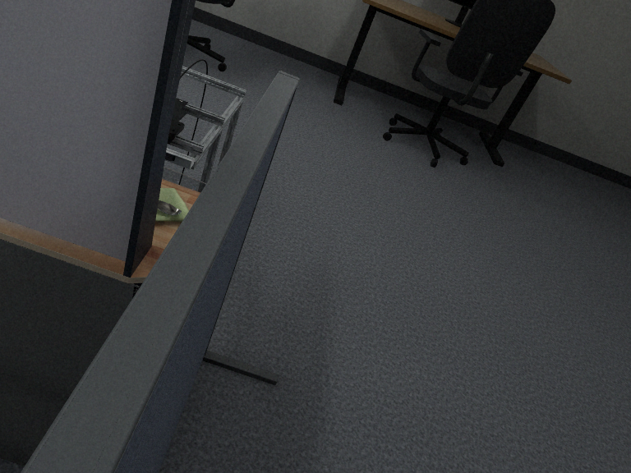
From the camera, how far is point column 255, row 441?
around 1.25 m

Quick one: how much further out is point column 282, row 149 than point column 255, row 236?
around 0.74 m

Seen from the camera, which is farther off, point column 415, row 240 or point column 241, row 357?
point column 415, row 240

Is point column 309, row 326 set back farther from the camera than point column 356, row 271? Yes or no?
no

